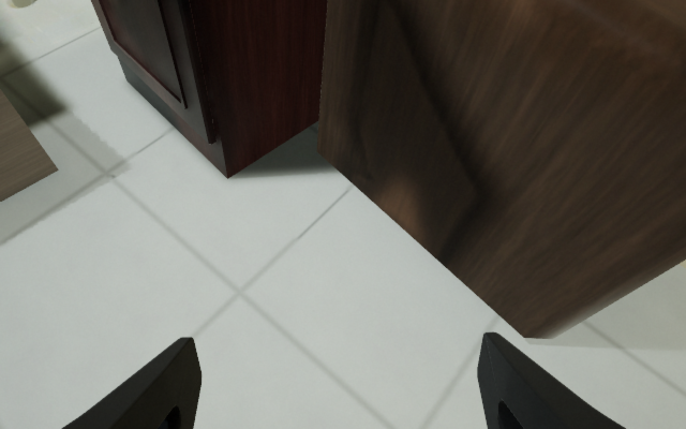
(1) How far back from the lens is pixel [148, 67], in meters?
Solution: 0.704 m, roughly.
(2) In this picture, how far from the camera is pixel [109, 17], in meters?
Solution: About 0.699 m from the camera.
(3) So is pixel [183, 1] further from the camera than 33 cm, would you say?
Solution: Yes
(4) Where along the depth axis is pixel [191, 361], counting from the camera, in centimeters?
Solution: Roughly 10.5 cm.
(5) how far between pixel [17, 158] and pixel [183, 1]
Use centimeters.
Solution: My estimate is 39.3 cm.
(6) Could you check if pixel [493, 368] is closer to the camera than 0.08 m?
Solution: No
